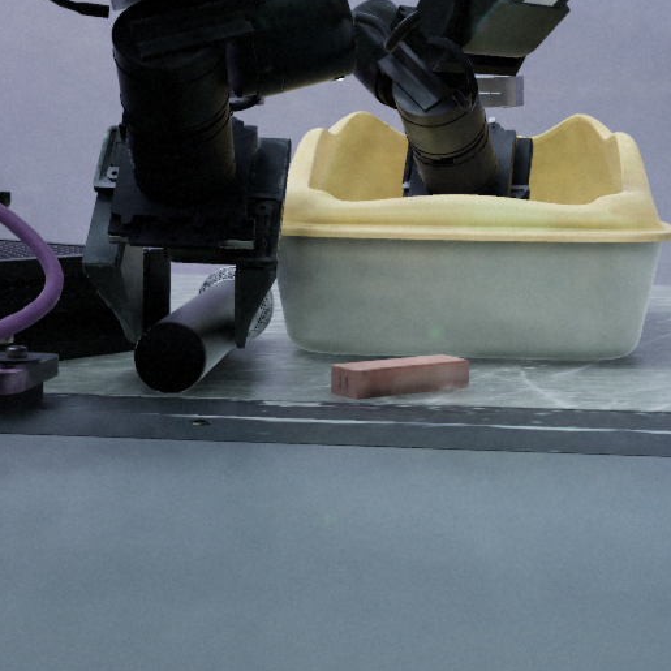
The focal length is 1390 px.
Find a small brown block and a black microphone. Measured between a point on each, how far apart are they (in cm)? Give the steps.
Small brown block: pixel (438, 374), depth ~ 75.4 cm
Black microphone: pixel (177, 342), depth ~ 73.4 cm
Difference across the image ~ 13.9 cm
Depth difference = 75.4 - 73.4 = 2.0 cm
Distance = sqrt(difference across the image**2 + depth difference**2) = sqrt(13.9**2 + 2.0**2) = 14.0 cm
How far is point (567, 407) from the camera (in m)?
0.71
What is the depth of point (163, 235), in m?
0.76
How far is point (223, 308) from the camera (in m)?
0.82
